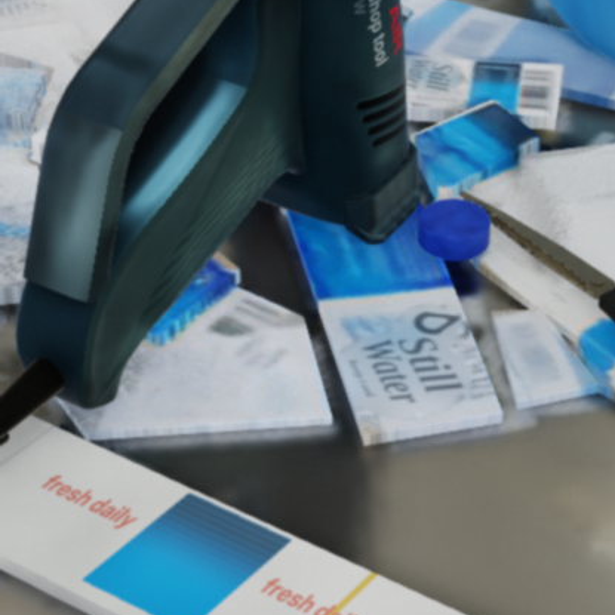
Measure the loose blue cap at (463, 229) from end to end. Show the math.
Actual size ≈ 2.9 cm
Opposite edges: (417, 229), (490, 229)
Apparent size = 490 - 417 = 73 px
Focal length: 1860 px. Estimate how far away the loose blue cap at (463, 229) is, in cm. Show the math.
Depth = focal length · actual size / apparent size = 1860 · 2.9 / 73 = 73.9 cm
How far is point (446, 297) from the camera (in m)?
0.721
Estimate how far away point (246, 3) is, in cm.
65.2
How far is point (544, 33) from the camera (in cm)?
88.7
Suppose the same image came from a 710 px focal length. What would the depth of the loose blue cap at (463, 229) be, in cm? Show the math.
Depth = focal length · actual size / apparent size = 710 · 2.9 / 73 = 28.2 cm
